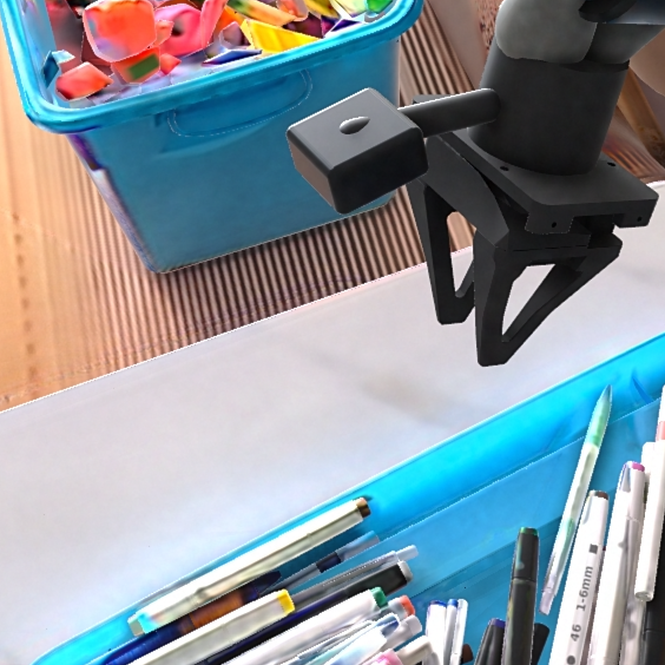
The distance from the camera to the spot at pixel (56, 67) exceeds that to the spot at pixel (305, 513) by 449 millimeters.
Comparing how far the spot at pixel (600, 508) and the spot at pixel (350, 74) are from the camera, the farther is the spot at pixel (350, 74).
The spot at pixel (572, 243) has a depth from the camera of 561 millimeters.
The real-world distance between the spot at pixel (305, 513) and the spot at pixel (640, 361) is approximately 212 millimeters.
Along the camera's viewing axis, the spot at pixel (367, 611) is 694 millimeters out.
